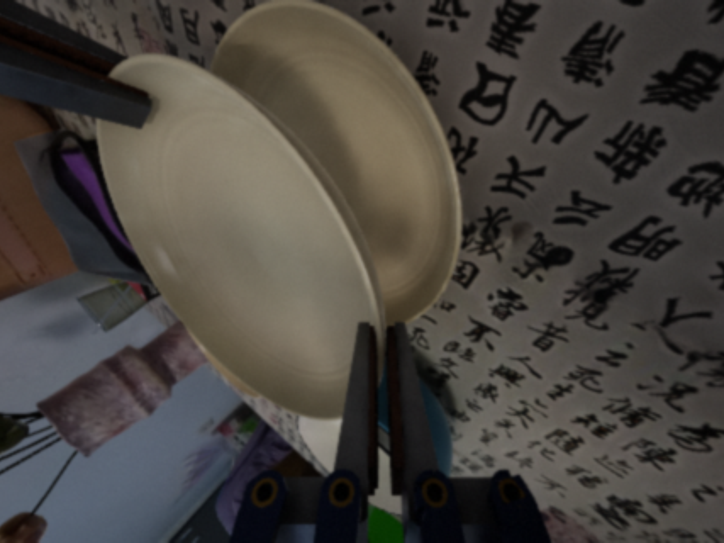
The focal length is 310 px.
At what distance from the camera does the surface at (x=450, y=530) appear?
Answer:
6.7 cm
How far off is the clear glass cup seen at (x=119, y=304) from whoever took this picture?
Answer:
63.3 cm
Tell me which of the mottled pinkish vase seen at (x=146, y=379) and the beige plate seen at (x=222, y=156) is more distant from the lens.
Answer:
the mottled pinkish vase
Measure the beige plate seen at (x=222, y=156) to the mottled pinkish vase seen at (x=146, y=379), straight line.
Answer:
59.0 cm
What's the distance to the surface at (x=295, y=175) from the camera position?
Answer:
13.1 cm
